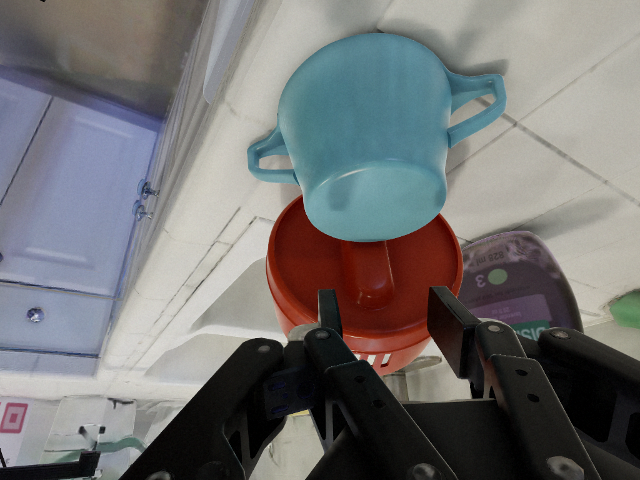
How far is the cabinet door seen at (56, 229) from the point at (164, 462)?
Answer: Approximately 44.4 inches
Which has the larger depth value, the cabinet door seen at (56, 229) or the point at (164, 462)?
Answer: The cabinet door seen at (56, 229)
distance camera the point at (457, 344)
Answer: Approximately 5.2 inches
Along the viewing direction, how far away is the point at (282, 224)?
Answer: Approximately 9.5 inches
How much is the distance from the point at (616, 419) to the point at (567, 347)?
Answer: Approximately 0.8 inches
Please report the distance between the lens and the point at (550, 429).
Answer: Approximately 2.9 inches
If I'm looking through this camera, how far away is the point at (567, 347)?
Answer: Approximately 4.3 inches
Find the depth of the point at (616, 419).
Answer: Approximately 3.9 inches
